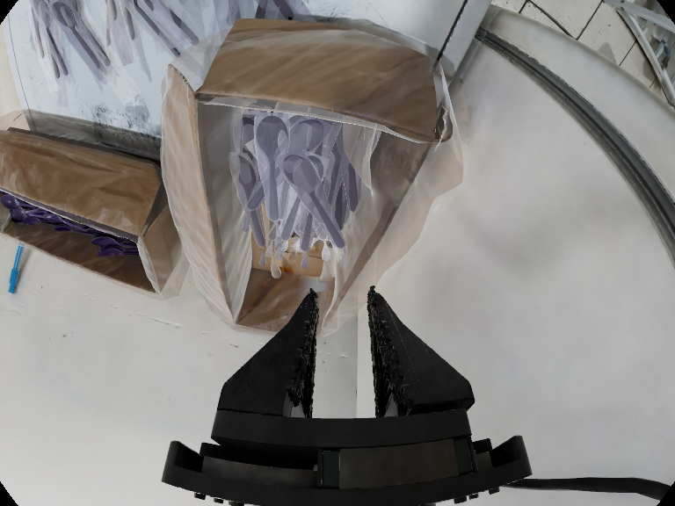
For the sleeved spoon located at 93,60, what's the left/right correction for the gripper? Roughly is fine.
To line the gripper up with the sleeved spoon located at 93,60, it needs to move 34 cm left.

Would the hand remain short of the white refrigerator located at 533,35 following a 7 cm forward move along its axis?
Yes.

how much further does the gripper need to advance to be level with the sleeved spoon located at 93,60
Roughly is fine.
The fingertips would draw level with the sleeved spoon located at 93,60 after a forward move of 23 cm.

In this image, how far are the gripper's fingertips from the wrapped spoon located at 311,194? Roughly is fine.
The Euclidean distance from the gripper fingertips to the wrapped spoon located at 311,194 is 19 cm.

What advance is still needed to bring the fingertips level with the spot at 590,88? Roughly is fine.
The along-axis distance from the fingertips to the spot at 590,88 works out to 6 cm.

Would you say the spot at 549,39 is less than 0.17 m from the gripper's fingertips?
No.

